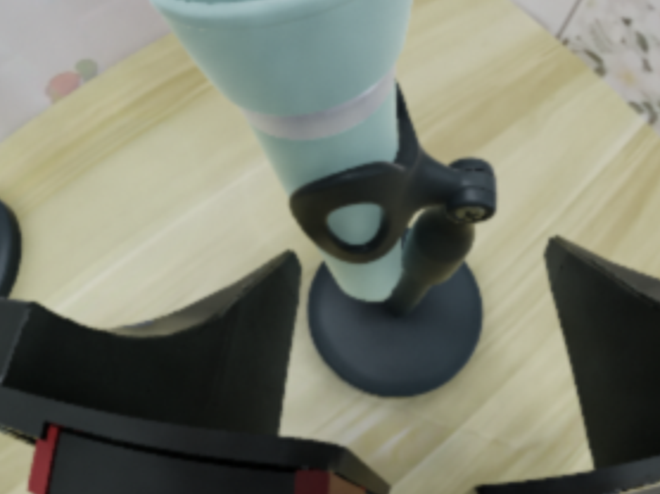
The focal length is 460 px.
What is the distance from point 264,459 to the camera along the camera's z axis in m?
0.034

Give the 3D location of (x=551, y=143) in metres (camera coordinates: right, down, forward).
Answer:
(0.186, -0.085, 0.343)

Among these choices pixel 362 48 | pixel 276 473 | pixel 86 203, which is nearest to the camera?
pixel 276 473

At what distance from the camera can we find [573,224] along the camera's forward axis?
31.7cm

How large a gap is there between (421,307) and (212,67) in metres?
0.232

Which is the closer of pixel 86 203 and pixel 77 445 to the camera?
pixel 77 445

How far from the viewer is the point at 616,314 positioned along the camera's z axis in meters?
0.091

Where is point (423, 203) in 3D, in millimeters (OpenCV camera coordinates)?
(27, -13, 131)

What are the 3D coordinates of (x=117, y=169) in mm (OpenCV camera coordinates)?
(-170, -56, 331)

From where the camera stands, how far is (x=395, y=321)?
0.272m

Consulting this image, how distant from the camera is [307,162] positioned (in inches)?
3.73

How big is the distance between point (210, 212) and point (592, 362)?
0.270m

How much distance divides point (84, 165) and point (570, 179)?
1.309 ft

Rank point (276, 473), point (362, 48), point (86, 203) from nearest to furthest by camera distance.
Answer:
point (276, 473) → point (362, 48) → point (86, 203)

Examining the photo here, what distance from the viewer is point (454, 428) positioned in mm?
268

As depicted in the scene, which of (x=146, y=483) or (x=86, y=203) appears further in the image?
(x=86, y=203)

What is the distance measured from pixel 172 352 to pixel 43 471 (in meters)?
0.045

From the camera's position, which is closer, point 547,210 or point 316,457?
point 316,457

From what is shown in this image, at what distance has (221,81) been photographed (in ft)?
0.228

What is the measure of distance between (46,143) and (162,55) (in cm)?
13.2

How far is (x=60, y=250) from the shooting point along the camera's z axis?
0.308 meters

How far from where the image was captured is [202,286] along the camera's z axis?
0.987 feet

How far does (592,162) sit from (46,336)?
395mm
